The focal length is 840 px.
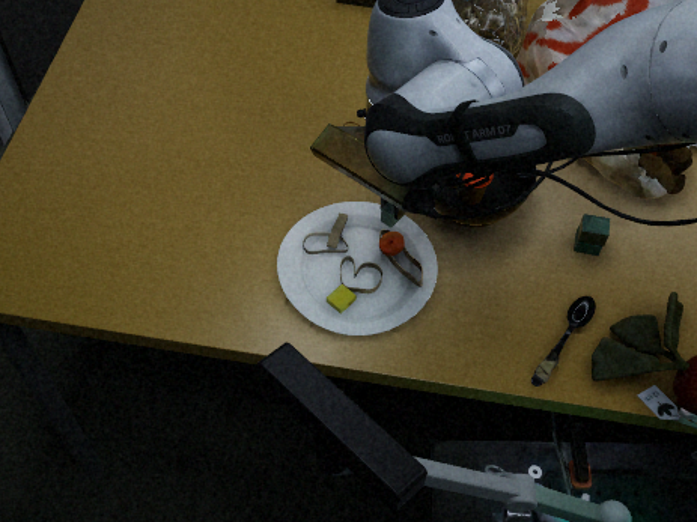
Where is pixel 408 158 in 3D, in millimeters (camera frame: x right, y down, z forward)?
(57, -98, 812)

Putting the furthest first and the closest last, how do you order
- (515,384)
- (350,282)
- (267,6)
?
1. (267,6)
2. (350,282)
3. (515,384)

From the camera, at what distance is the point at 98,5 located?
154.1 centimetres

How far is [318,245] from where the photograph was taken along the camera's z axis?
4.064 ft

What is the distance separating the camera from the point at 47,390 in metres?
1.539

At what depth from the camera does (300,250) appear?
4.011 ft

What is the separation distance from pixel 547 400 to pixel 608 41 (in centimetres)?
56.5

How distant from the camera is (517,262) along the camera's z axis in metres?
1.232

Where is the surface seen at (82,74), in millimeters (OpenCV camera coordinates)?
(-461, -323, 1437)

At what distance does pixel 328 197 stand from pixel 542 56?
394mm

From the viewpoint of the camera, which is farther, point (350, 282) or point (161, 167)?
point (161, 167)

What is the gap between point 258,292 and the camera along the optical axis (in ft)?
3.914

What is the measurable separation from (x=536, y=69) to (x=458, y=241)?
312 millimetres

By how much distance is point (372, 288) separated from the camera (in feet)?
3.935

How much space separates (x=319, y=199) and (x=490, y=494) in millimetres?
555

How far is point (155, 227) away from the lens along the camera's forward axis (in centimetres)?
125.4

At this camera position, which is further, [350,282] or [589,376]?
[350,282]
